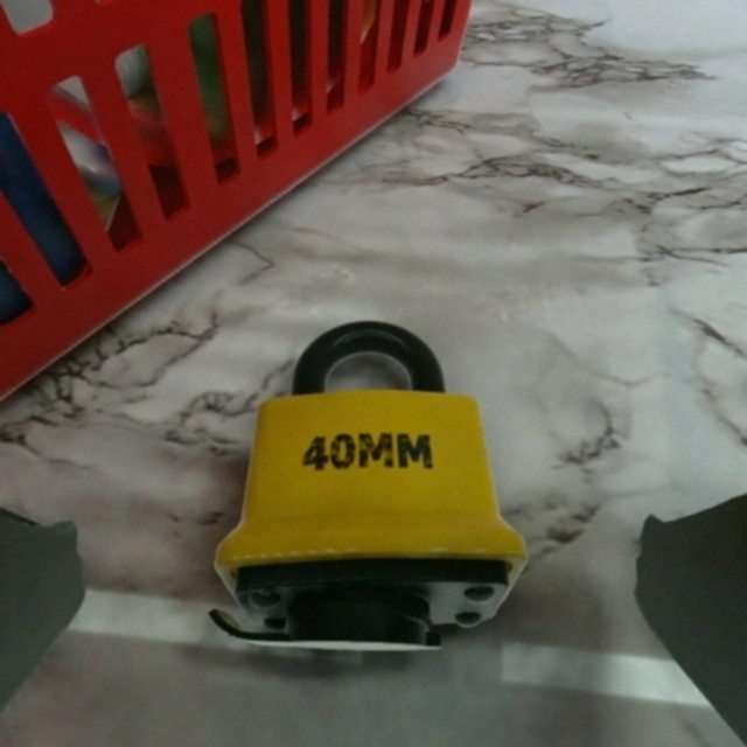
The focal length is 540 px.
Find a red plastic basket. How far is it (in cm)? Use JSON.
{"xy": [411, 57], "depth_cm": 17.8}
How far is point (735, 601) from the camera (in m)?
0.07
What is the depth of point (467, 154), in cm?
18.7
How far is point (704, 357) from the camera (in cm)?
13.8
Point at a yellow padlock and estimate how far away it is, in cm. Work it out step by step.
Location: (330, 495)
Edge pixels: (249, 462), (523, 541)
Size in pixels = √((523 - 249)² + (541 - 462)²) = 285 px
Physical size ≈ 4.8 cm
Depth = focal length × physical size / size in pixels = 540 × 4.8 / 285 = 9.1 cm
